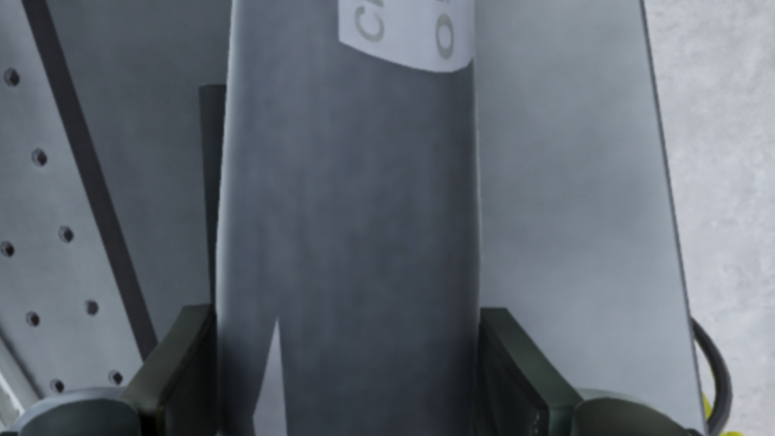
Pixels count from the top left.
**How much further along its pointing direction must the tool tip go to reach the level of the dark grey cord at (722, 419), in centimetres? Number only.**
9.6

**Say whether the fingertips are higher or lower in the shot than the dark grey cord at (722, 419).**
higher

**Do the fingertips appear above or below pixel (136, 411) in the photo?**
above

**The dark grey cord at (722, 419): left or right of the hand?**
right

